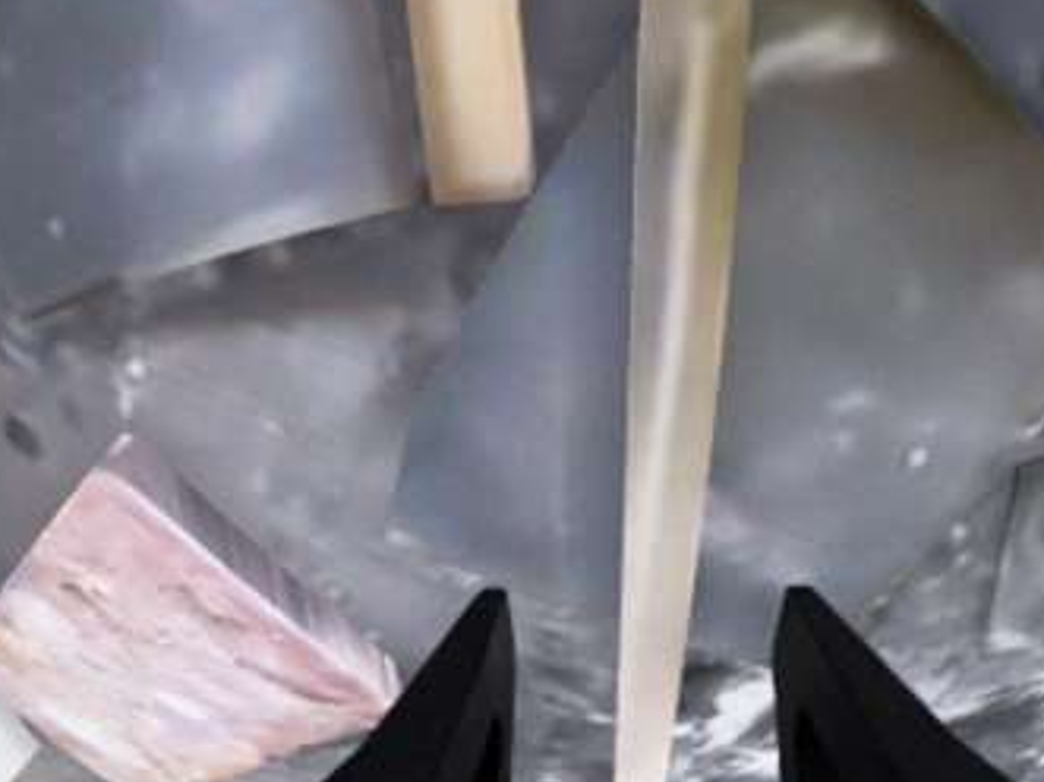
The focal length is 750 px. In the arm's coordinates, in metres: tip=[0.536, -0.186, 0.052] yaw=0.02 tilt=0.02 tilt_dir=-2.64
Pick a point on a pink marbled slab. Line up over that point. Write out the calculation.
Pink marbled slab: pixel (156, 666)
Going straight down, the gripper lands at: (645, 599)
Offset right in the image: about -0.088 m
Offset up in the image: about -0.027 m
Image right, in the arm's axes = (cos(yaw), sin(yaw)) = (cos(0.02), sin(0.02)) = (1.000, 0.020)
Image up, in the arm's axes = (-sin(yaw), cos(yaw)) = (-0.020, 1.000)
Move = offset right * image right + offset up * image up = -0.088 * (1.000, 0.020) + (-0.027) * (-0.020, 1.000) = (-0.087, -0.029) m
Target = tip + move = (0.536, -0.186) + (-0.087, -0.029) = (0.449, -0.215) m
Distance to move = sqrt((-0.087)^2 + (-0.029)^2) = 0.092 m
Already lined up (within 0.02 m)? 0.092 >= 0.02, so no
